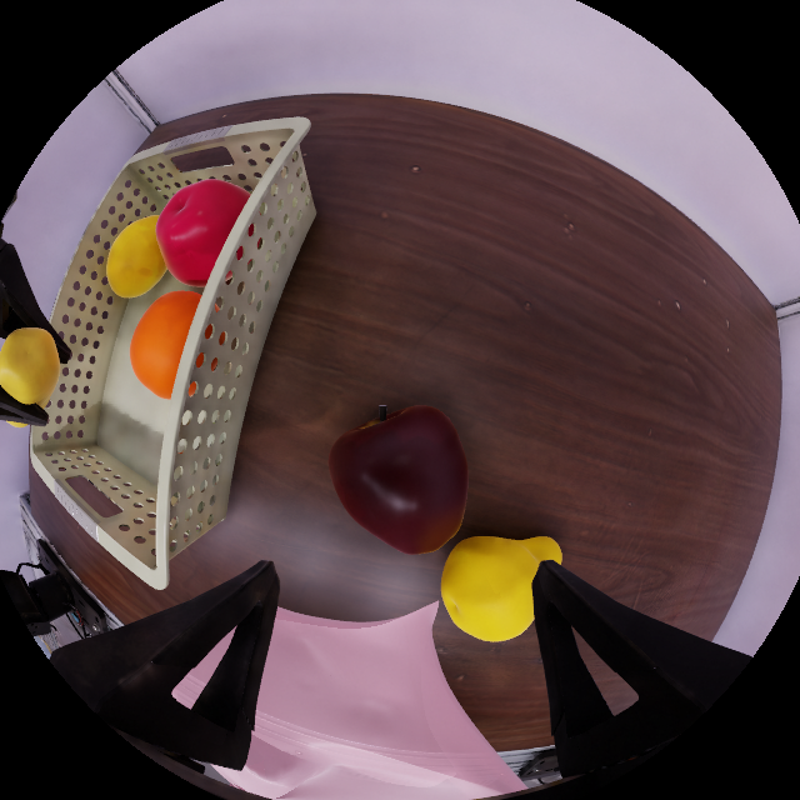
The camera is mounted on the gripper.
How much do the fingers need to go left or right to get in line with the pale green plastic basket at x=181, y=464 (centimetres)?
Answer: 11.8 cm left
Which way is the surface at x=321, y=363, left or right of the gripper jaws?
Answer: left
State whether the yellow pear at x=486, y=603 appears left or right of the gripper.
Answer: right
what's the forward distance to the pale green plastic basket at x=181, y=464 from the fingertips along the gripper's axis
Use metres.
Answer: 0.044 m
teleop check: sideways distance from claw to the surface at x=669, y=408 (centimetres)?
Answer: 23.1 cm right
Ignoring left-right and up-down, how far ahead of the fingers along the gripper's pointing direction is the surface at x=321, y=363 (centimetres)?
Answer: 13.0 cm
